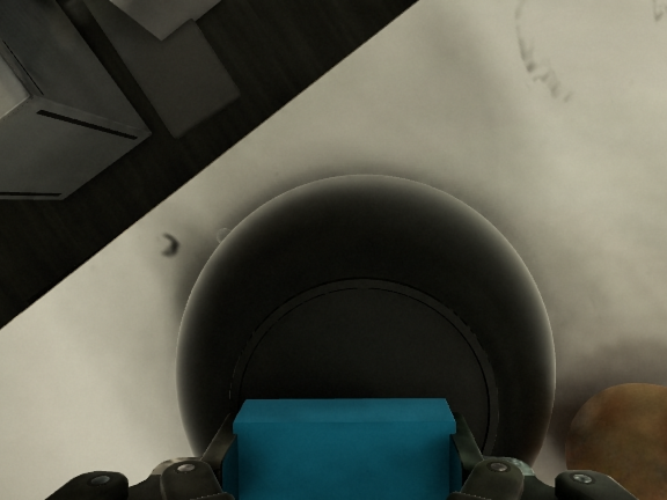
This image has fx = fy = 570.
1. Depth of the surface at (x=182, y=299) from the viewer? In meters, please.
Roughly 0.269 m from the viewpoint.
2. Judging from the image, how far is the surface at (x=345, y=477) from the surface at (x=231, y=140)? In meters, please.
Approximately 1.002 m.
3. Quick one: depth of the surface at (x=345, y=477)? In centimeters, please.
16.4 cm from the camera.
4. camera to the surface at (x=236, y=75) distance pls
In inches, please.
It's 43.1 in away.
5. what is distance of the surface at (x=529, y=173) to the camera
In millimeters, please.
Estimated at 254 mm.
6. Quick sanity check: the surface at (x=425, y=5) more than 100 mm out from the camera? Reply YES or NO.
YES
